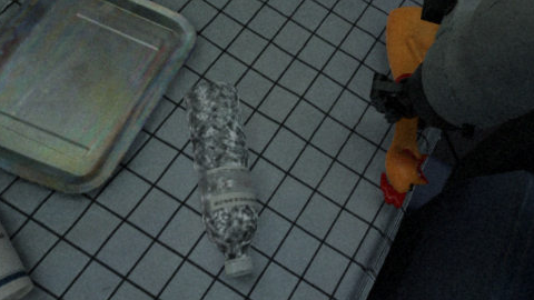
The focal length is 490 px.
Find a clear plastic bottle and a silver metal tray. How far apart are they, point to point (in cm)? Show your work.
Clear plastic bottle: pixel (229, 179), depth ≈ 49.5 cm
Silver metal tray: pixel (57, 110), depth ≈ 53.8 cm
Difference in the image plane ≈ 21.1 cm
Depth difference = 53.8 − 49.5 = 4.3 cm
Straight-line distance = √(difference in the image plane² + depth difference²) = √(21.1² + 4.3²) = 21.5 cm
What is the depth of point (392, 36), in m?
0.597
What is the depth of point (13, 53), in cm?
55.1
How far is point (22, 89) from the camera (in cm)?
53.9
